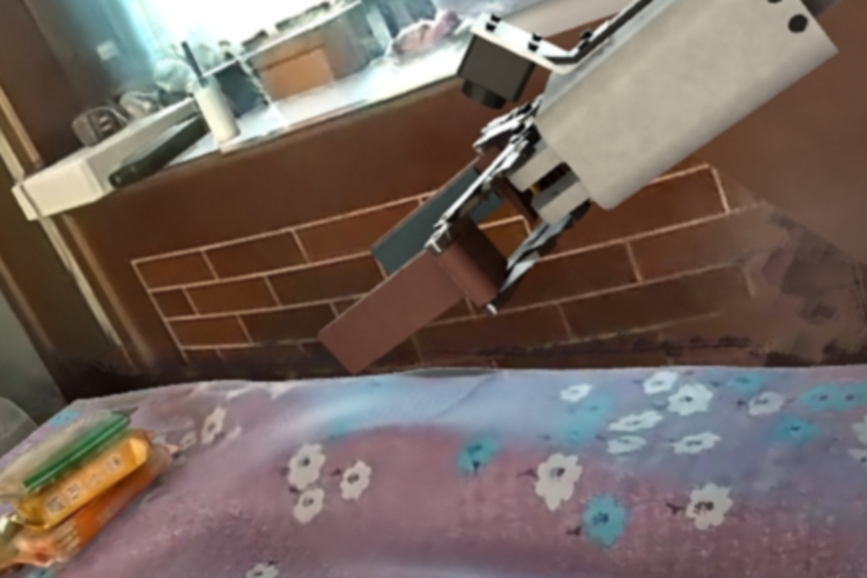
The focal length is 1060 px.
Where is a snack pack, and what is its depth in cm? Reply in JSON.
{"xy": [98, 517], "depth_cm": 66.7}
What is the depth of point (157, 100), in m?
1.644
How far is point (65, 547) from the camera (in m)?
0.649
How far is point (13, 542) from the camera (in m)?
0.680
